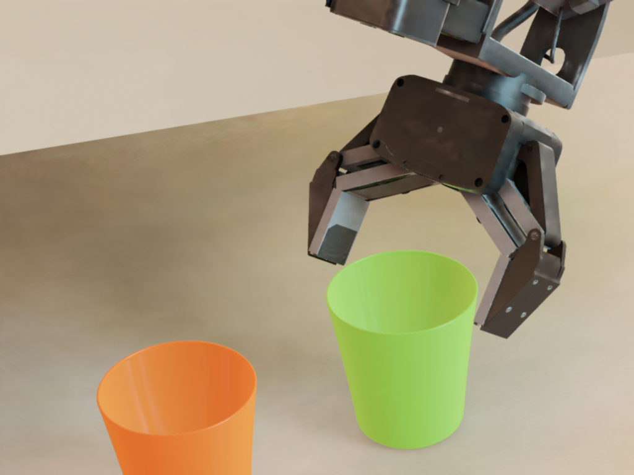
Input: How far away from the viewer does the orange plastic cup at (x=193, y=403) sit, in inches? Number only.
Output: 42.0
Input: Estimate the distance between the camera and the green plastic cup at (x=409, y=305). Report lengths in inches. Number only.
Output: 44.1
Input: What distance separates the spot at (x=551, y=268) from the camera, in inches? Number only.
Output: 40.6
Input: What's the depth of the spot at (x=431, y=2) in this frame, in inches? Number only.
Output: 38.6
